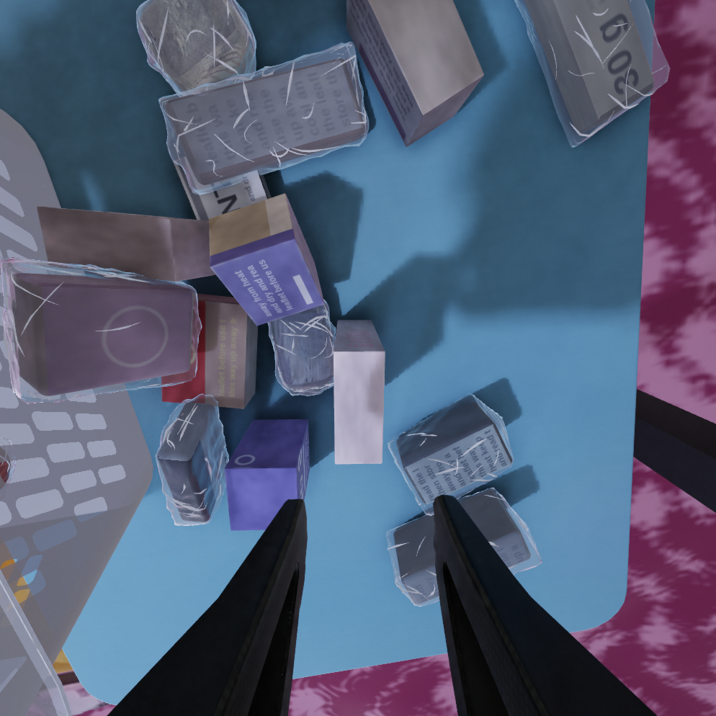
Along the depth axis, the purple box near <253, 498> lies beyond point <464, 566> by 96 mm.
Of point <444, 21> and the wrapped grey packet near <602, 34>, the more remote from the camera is the wrapped grey packet near <602, 34>.
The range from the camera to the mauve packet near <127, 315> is 130 mm.
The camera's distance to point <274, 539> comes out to 77 mm.
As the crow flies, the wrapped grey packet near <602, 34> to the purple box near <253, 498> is 257 mm.
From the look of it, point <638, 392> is 358 mm from the camera.
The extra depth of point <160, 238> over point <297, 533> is 49 mm.
